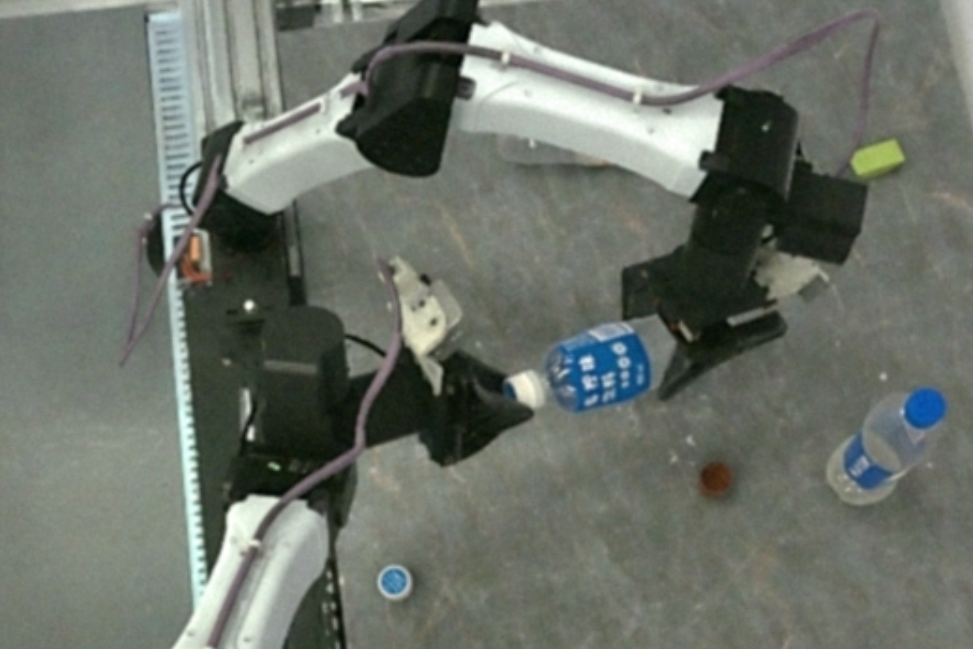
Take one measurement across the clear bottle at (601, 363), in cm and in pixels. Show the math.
Actual span ≈ 6.8 cm
Opposite edges: (590, 328), (614, 405)
Span in pixels = √((614 - 590)² + (405 - 328)²) = 81 px
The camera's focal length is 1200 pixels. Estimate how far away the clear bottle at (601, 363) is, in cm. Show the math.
Depth = focal length × actual span / span in pixels = 1200 × 6.8 / 81 = 100.7 cm
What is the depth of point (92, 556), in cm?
112.0
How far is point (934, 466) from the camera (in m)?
1.167
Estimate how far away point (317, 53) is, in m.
1.244
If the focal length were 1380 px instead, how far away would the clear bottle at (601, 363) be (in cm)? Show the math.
Depth = focal length × actual span / span in pixels = 1380 × 6.8 / 81 = 115.9 cm
